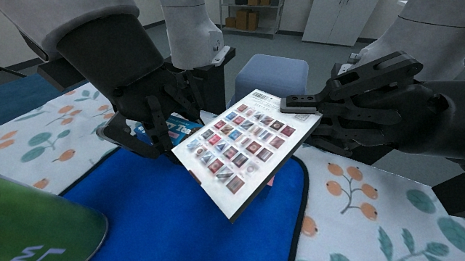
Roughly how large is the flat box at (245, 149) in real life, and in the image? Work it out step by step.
Actual span ≈ 12.3 cm
Edge pixels: (201, 187), (289, 113)
Span in the image = √((289 - 201)² + (187 - 113)²) = 115 px
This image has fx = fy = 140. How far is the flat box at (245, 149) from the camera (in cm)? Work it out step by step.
Distance = focal length · actual span / span in the image = 140 · 12.3 / 115 = 15.0 cm
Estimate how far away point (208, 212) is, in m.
0.183
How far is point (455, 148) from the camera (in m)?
0.123
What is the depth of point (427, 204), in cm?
19.0
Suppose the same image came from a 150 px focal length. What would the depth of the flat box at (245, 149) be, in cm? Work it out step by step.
Distance = focal length · actual span / span in the image = 150 · 12.3 / 115 = 16.0 cm
